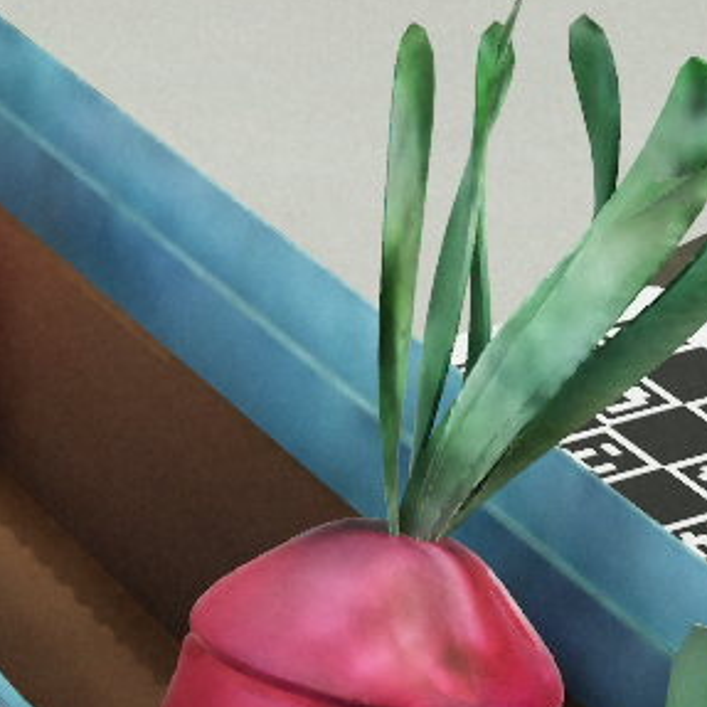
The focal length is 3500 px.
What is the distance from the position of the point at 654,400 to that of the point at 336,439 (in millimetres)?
259

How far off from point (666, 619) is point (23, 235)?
0.534 ft

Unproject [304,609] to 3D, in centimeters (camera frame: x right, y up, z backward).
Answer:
(-0.6, -3.1, -42.3)

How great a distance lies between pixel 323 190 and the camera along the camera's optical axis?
7.758ft

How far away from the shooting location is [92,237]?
556 mm

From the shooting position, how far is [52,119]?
1.885 ft

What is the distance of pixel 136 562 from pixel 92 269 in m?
0.049

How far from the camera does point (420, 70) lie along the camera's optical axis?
0.431 metres

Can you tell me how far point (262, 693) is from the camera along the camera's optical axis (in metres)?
0.420

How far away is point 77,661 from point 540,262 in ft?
5.818

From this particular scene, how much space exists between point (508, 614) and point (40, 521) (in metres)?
0.147

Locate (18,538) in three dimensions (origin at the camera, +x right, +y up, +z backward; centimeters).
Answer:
(-5.3, -2.9, -55.6)

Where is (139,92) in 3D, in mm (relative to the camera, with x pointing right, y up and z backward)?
(-153, 186, -2497)

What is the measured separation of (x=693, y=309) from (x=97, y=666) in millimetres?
132

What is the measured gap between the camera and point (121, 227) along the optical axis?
54.9cm

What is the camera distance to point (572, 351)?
421 mm

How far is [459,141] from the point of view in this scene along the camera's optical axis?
245.9 centimetres

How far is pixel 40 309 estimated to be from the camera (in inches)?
22.23
